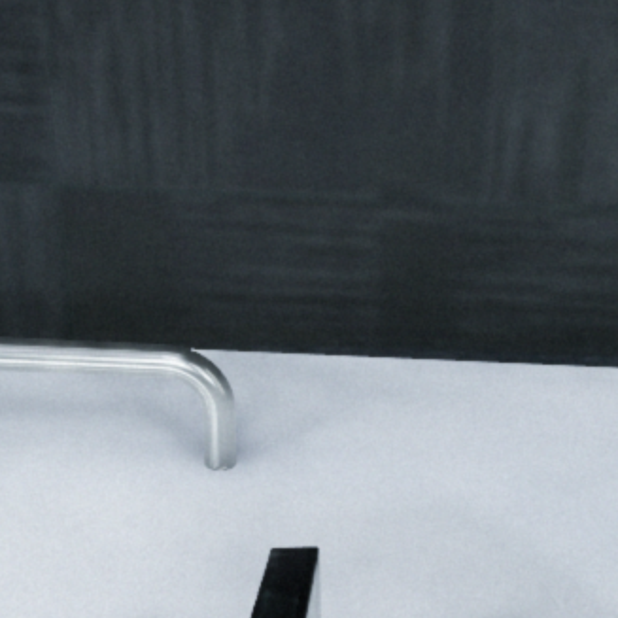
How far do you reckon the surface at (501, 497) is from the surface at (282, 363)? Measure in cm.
It's about 9.2 centimeters.
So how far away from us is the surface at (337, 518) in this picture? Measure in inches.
Somewhere near 9.3 inches.
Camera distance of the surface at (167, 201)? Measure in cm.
Around 86.9 centimeters.
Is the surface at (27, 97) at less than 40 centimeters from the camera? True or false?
False
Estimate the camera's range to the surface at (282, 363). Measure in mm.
Depth: 315 millimeters.
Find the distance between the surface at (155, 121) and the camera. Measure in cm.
84.7 centimeters from the camera.
